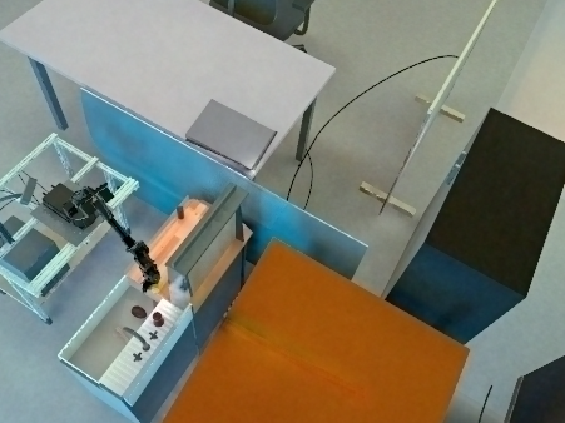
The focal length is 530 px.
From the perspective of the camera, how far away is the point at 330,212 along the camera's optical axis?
279.9 cm

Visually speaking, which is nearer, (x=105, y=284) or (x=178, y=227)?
(x=178, y=227)

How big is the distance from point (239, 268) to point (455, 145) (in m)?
1.59

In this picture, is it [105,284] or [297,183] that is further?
[297,183]

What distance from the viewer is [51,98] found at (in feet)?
8.81

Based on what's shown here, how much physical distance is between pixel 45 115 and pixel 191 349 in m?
1.61

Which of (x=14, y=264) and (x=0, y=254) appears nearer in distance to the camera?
(x=0, y=254)

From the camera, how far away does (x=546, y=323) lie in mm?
2592

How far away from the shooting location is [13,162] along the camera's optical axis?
2.79 m

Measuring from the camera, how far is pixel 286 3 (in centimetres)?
287.1

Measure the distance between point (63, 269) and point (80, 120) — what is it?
1008 millimetres

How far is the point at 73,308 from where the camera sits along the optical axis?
2.44 m

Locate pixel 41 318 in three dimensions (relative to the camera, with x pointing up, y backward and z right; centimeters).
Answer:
(-44.9, -232.1, -101.3)

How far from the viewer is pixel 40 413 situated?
7.305ft

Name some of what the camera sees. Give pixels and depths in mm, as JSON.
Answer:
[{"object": "laptop", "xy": [226, 139], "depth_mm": 2088}]

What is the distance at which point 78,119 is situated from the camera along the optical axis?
295.6cm

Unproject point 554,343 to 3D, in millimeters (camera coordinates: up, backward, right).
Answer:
(-629, -2545, 1300)

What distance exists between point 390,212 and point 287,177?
0.58 m
